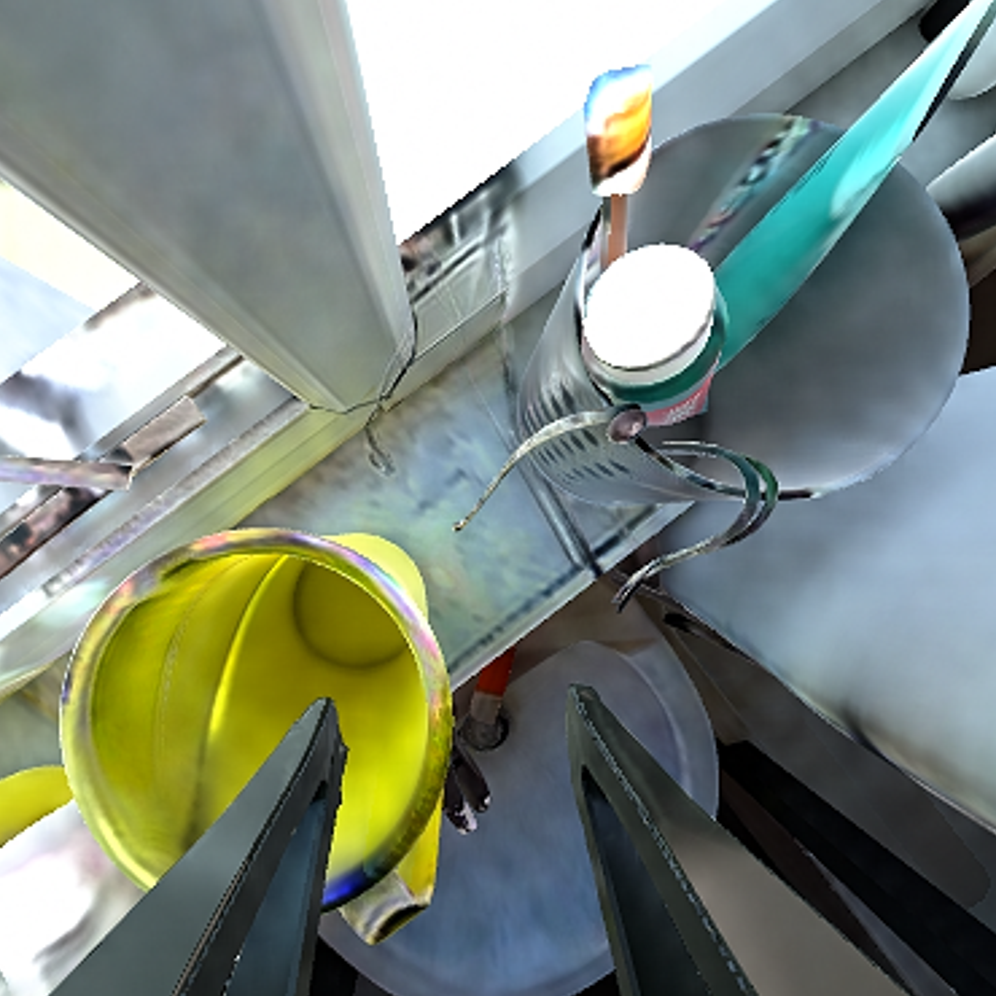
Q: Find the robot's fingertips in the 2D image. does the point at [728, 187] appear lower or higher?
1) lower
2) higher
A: 2
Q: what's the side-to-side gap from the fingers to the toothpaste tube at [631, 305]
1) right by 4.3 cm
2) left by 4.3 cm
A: 1
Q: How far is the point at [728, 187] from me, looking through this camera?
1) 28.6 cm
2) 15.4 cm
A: 2
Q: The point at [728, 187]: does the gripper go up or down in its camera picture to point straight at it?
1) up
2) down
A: 1
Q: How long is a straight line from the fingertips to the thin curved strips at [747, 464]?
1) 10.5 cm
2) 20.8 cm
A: 1
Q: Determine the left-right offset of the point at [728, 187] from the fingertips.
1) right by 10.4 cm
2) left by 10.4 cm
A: 1
